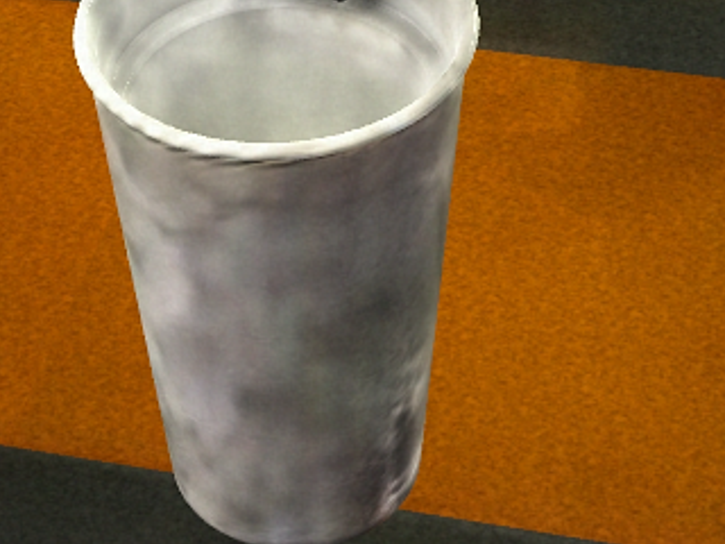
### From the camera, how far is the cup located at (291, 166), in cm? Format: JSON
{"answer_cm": 55}

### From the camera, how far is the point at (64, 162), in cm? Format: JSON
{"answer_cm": 236}

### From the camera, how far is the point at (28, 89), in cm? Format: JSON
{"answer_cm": 244}

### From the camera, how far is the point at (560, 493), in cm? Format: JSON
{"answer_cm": 205}

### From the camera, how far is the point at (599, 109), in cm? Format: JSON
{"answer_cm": 239}

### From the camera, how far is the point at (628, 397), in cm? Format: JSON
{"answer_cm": 213}

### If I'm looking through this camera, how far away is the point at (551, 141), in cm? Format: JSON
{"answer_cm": 236}

